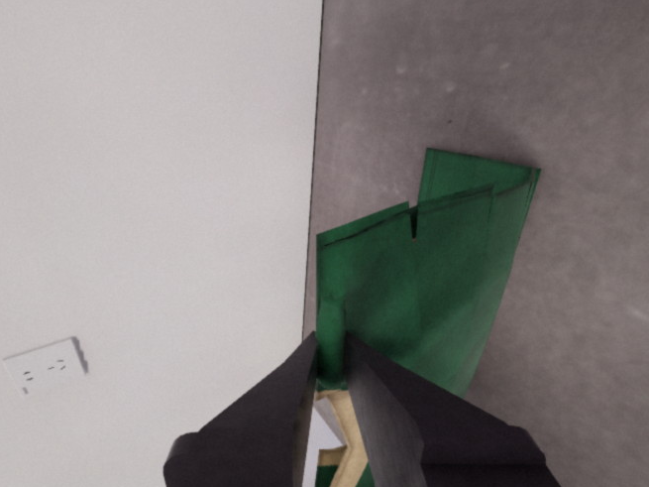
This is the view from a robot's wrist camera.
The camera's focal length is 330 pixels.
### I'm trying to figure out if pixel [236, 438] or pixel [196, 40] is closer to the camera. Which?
Pixel [236, 438].

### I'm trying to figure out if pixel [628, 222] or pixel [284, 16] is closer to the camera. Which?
Pixel [628, 222].

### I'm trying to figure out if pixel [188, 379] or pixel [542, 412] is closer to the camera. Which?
Pixel [542, 412].

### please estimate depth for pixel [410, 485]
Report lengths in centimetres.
Approximately 8.1 centimetres.

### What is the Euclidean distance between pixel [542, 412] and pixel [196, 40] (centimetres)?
Approximately 66.3 centimetres.

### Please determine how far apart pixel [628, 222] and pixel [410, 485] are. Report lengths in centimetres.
Approximately 34.8 centimetres.

